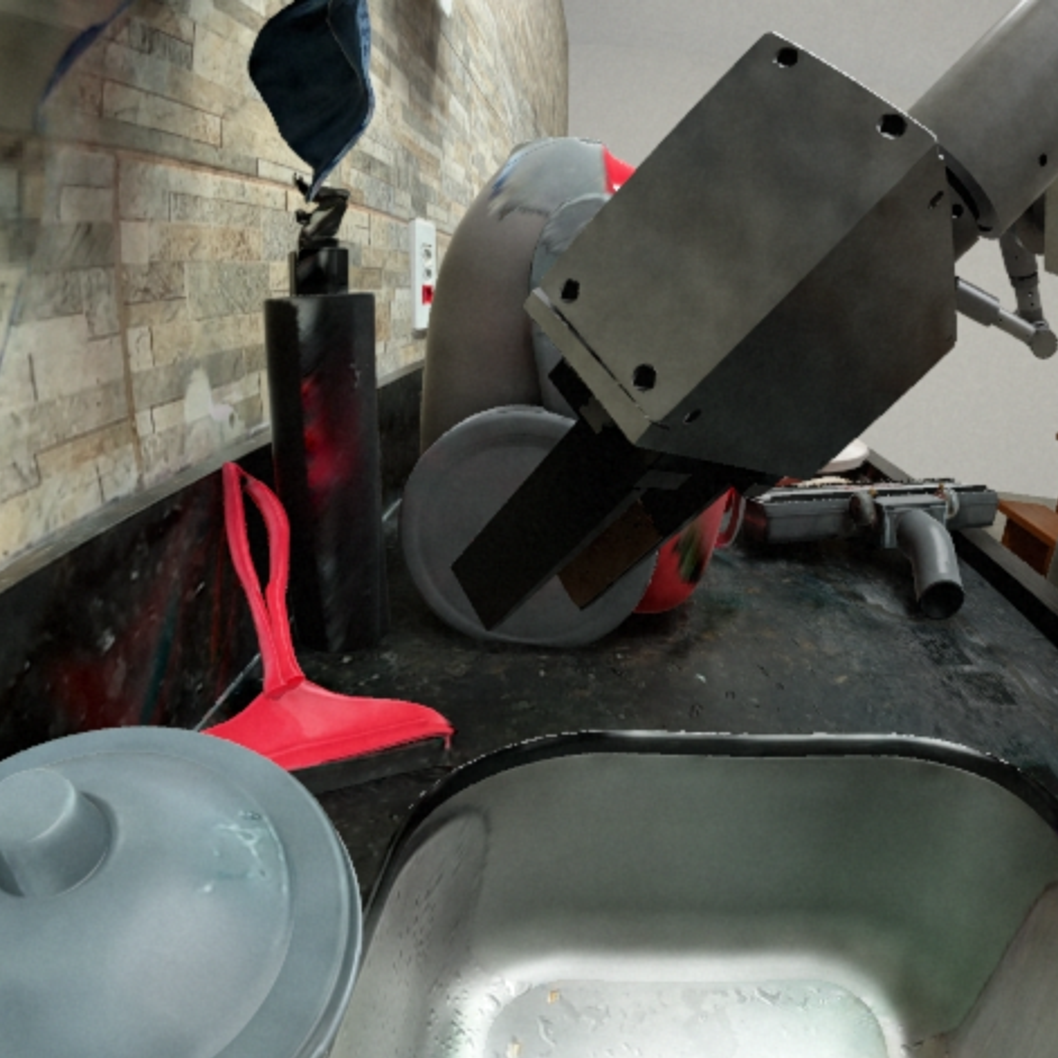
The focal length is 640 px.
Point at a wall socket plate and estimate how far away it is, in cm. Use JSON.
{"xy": [421, 257], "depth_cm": 67.6}
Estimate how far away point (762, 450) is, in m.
0.165
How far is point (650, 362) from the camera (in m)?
0.115
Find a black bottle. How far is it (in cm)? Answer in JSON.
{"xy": [333, 609], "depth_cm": 35.1}
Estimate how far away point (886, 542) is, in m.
0.456
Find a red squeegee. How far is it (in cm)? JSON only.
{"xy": [333, 728], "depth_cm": 27.9}
